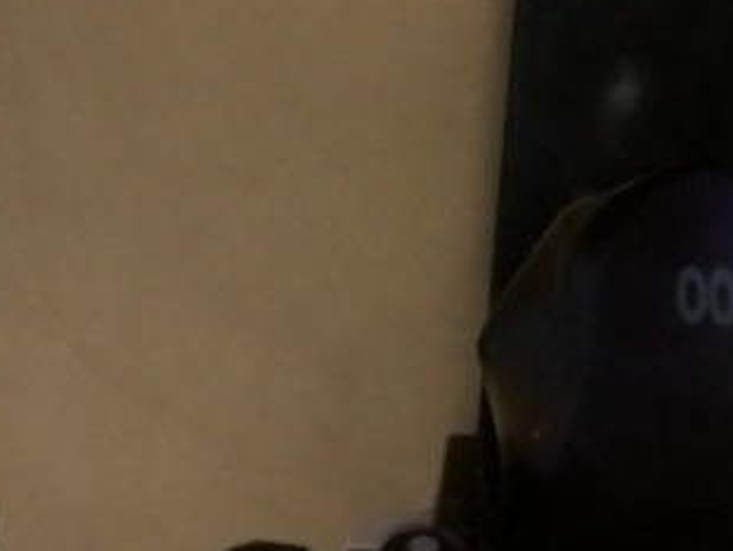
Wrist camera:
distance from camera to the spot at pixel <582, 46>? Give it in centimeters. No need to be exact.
around 18 centimetres
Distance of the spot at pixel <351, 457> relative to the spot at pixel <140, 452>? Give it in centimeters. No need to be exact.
around 5 centimetres
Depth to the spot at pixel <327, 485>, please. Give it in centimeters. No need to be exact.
around 22 centimetres
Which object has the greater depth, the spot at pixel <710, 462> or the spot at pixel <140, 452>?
the spot at pixel <140, 452>
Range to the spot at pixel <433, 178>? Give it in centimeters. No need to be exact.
around 20 centimetres
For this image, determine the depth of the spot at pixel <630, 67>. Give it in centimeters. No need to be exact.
around 18 centimetres
